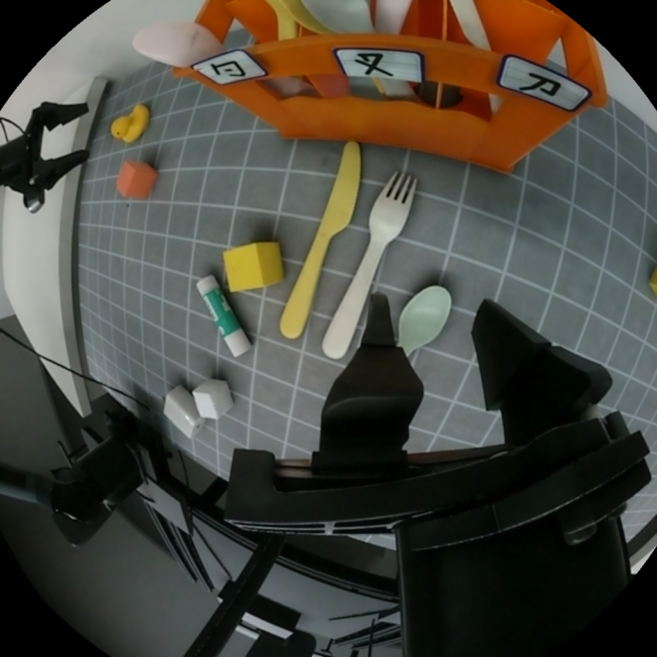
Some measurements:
The distance between the lens and the white fork at (388, 221) is 18 centimeters.
The distance between the lens and the yellow knife at (300, 294) is 22 centimeters.
The distance between the lens and the green spoon at (431, 299) is 19 centimeters.
The distance between the lens and the yellow cube at (260, 265) is 20 centimeters.
The distance between the lens and the white block at (190, 420) is 28 centimeters.
